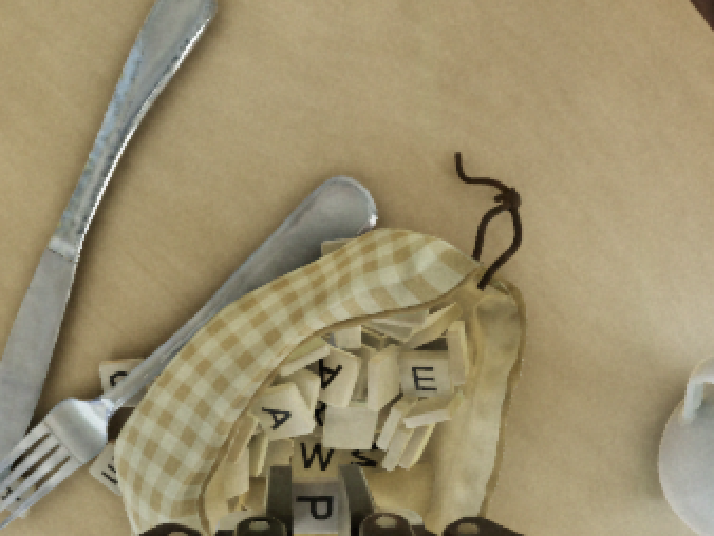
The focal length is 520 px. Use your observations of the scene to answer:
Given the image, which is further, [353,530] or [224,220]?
[224,220]

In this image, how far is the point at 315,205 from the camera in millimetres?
192

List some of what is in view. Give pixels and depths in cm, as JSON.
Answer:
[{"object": "silver knife", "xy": [49, 302], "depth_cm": 17.7}, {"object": "fork", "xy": [77, 420], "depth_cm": 18.1}]

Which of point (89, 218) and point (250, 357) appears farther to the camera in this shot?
point (89, 218)

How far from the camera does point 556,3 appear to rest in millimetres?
212

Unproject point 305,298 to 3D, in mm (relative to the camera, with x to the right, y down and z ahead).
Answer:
(-16, 9, 154)

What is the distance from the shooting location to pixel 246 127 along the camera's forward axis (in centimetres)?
19.3

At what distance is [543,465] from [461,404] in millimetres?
69

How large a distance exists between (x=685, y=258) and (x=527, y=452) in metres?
0.125

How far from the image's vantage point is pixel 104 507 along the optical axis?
0.612ft

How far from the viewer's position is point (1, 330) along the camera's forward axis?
0.180 metres

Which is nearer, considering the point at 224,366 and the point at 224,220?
the point at 224,366

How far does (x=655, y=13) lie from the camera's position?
0.723 ft

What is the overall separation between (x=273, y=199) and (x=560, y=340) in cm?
13.5

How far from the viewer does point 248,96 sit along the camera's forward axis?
0.634 feet

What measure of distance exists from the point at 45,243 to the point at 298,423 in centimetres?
12.5

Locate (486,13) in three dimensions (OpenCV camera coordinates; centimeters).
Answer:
(6.0, -11.3, 20.7)

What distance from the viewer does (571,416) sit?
0.706ft
